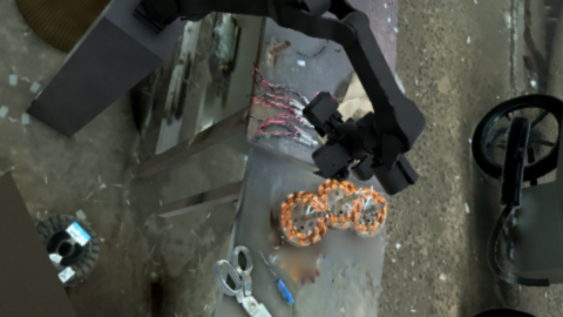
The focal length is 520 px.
Of the pair the blue handled screwdriver at pixel [284, 289] and the point at [54, 103], the one farther out is the point at [54, 103].
The vector from the point at [73, 231] to the steel shears at pixel [256, 314] has a length of 21.6 inches.
Relative to the camera, the steel shears at pixel [256, 314] sits at a depth of 42.3 inches.
The motor stator at pixel [302, 209] is at a depth of 46.0 inches.
